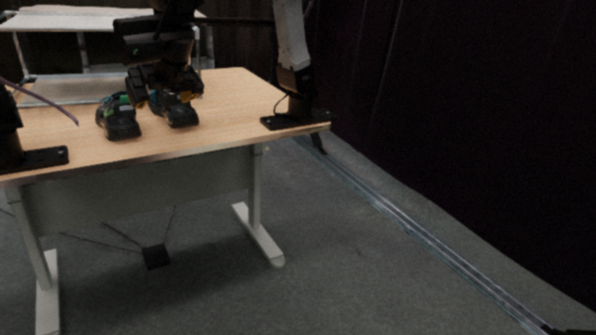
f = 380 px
What is the depth value of the black sandal at (117, 109), in feet? Number only. -> 2.6
Give the depth of the spot at pixel (519, 95) relative to the camera. Use feet. Number only. -> 4.8
Length of the straight line joining the spot at pixel (464, 231) and the black sandal at (117, 109), in feet? Number only. -> 4.8
What's the distance from my viewpoint to the spot at pixel (286, 204), in feet? Number only. -> 5.8
Using depth, how far is the spot at pixel (169, 258) from the spot at pixel (519, 95), in feet? Number only. -> 4.8
is the spot at pixel (240, 210) closer than 3 ft to the camera
Yes or no? -> No.
How much farther from the viewer is the spot at pixel (464, 231) than the spot at pixel (169, 258), in feet? Number only. -> 1.0
What distance separates the spot at pixel (432, 71) from the camera, in feet? Number only. -> 5.9
